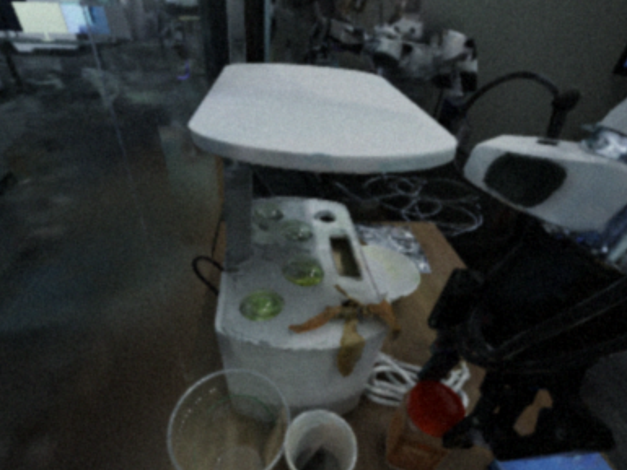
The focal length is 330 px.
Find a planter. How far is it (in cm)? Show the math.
Pixel: (263, 257)
Edges: (229, 266), (372, 285)
Size in the image = sqrt((372 - 229)**2 + (285 - 266)**2) = 144 px
Real size ~ 14.9 cm
Depth = focal length * real size / size in the image = 330 * 14.9 / 144 = 34.1 cm
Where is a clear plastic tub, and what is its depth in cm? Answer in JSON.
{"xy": [220, 417], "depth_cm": 31.3}
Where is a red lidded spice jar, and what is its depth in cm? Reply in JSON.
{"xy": [401, 433], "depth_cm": 29.0}
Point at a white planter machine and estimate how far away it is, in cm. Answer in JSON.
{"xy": [308, 96], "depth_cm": 25.5}
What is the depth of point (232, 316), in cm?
29.2
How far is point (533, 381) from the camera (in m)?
0.197
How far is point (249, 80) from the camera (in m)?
0.285
